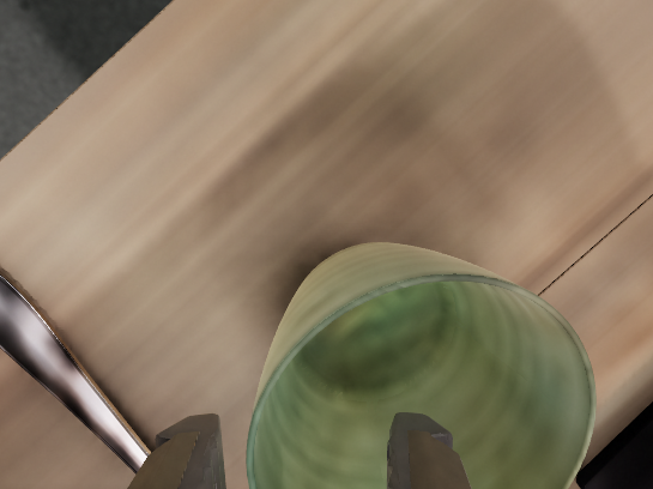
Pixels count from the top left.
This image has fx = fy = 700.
Prompt: From the TCP, which is closer: point <266, 65> or point <274, 201>?
(1) point <274, 201>
(2) point <266, 65>
Response: 1

Prompt: Along the gripper's forward direction, how far do the fingertips have left to the metal utensil?
(1) 9.9 centimeters
(2) 4.5 centimeters
Response: 2

Prompt: Is point <89, 234> within a radius of 4 centimeters around the gripper fingertips?
(1) No
(2) Yes
Response: 1

Prompt: Across and up/down, how far is the metal utensil from where the TCP is pointing?
(1) left 8.4 centimeters, up 0.9 centimeters
(2) right 8.4 centimeters, up 0.9 centimeters
Response: 1

